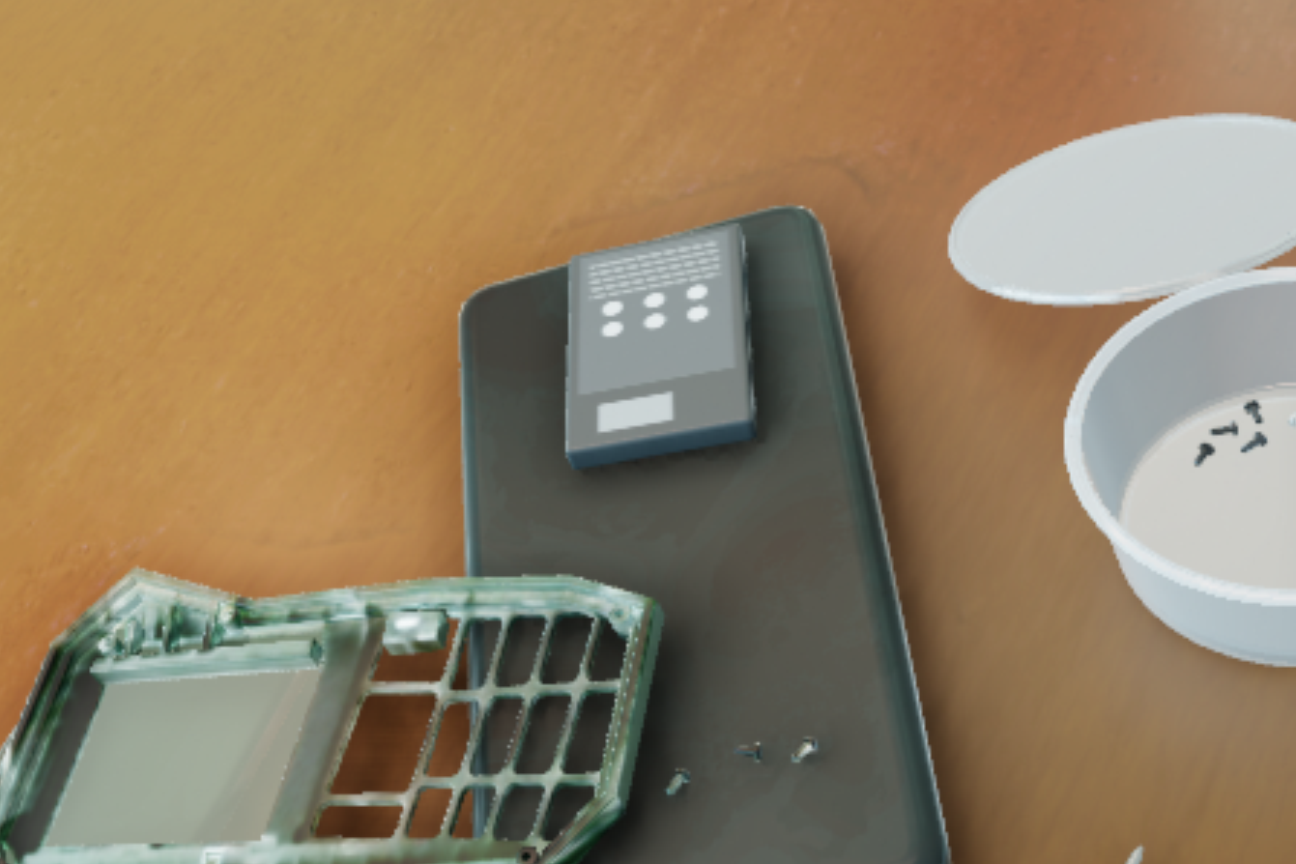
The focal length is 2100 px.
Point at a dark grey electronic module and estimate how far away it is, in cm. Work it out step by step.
Pixel: (694, 363)
Endpoints: (568, 351), (750, 340)
Size in pixels = sqrt((750 - 568)**2 + (351 - 340)**2) = 182 px
Physical size ~ 3.5 cm
Depth = focal length * physical size / size in pixels = 2100 * 3.5 / 182 = 40.4 cm
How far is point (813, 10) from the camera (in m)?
0.49
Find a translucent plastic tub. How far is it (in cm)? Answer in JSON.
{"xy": [1262, 563], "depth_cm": 34.7}
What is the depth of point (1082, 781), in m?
0.33
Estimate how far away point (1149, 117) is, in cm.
43.0
